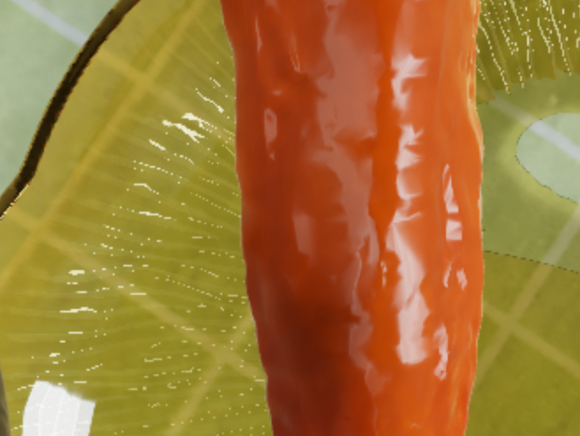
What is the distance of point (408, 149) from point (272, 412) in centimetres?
3.4

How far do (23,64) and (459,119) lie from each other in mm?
140

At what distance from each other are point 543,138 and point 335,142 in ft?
0.441

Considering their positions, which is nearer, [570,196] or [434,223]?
[434,223]

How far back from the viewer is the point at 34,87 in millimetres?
235

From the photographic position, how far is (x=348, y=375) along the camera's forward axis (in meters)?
0.115

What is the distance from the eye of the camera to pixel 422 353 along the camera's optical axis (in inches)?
4.59

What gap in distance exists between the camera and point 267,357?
0.396 feet

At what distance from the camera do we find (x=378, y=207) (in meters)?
0.113

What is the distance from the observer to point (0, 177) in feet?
0.759

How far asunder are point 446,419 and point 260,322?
2.4 cm

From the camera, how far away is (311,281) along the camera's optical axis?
4.55 inches

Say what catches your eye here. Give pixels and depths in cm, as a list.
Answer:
- orange carrot (367, 371): 11.4 cm

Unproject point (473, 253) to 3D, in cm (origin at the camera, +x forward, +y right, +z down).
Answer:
(12.2, 2.1, 0.4)

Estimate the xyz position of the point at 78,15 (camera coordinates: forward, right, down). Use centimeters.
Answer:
(23.8, -4.6, -4.4)

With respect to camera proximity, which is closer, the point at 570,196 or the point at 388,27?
the point at 388,27

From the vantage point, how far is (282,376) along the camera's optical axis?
12.0 centimetres
